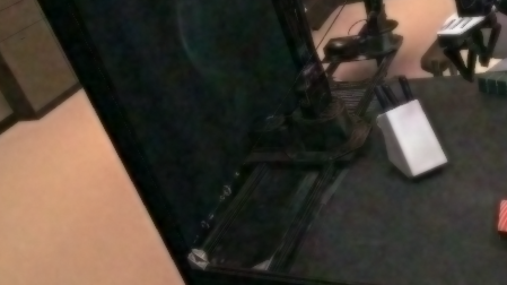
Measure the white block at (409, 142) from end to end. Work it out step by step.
Real size ≈ 13.7 cm
Opposite edges: (393, 108), (424, 172)
Size in pixels = √((424 − 393)² + (172 − 108)²) = 71 px
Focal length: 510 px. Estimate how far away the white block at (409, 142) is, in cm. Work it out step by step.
Depth = focal length × real size ÷ size in pixels = 510 × 13.7 ÷ 71 = 98.4 cm
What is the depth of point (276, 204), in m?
1.094
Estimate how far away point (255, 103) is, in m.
1.342
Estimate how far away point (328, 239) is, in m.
0.946
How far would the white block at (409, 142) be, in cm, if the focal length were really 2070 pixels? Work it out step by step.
Depth = focal length × real size ÷ size in pixels = 2070 × 13.7 ÷ 71 = 399.4 cm
